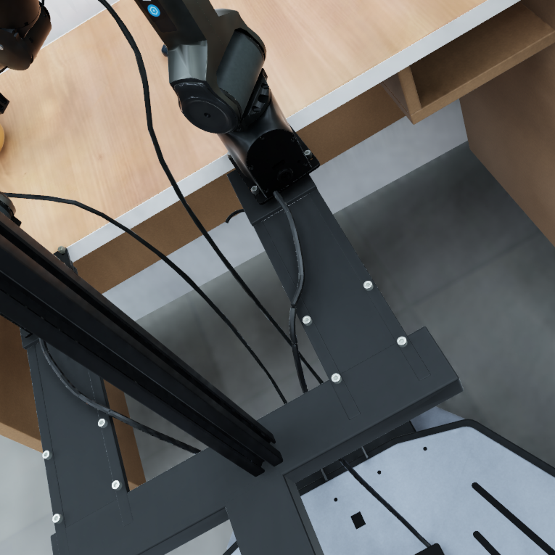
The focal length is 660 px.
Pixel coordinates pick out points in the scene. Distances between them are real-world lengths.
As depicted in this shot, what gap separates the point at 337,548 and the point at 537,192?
0.778 metres

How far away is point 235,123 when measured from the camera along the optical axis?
25.15 inches

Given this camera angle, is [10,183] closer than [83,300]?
No

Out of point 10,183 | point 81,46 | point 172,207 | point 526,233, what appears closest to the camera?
point 10,183

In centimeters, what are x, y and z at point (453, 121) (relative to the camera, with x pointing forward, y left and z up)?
(152.5, -40.5, 35.9)

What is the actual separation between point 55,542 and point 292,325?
0.306 meters

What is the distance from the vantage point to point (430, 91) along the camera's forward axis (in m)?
0.911

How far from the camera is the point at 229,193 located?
1.361 meters

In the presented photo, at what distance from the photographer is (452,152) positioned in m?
1.600

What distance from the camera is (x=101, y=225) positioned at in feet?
2.664

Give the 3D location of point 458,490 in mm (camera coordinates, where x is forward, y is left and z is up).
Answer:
(929, -253, -298)

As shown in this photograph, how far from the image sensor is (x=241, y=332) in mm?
1567

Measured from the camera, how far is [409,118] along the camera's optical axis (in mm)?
918

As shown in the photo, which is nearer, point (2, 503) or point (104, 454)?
point (104, 454)

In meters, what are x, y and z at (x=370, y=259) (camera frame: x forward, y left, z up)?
(1.535, -0.215, 0.042)

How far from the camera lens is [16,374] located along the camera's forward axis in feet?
3.948

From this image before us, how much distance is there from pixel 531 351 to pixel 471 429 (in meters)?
0.397

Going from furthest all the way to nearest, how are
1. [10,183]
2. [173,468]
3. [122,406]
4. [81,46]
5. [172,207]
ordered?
1. [122,406]
2. [172,207]
3. [81,46]
4. [10,183]
5. [173,468]

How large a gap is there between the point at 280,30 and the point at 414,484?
0.659 metres

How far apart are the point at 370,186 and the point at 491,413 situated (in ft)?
1.996

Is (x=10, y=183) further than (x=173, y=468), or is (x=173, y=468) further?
(x=10, y=183)

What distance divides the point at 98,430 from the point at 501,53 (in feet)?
2.312

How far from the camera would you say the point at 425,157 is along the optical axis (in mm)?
1582
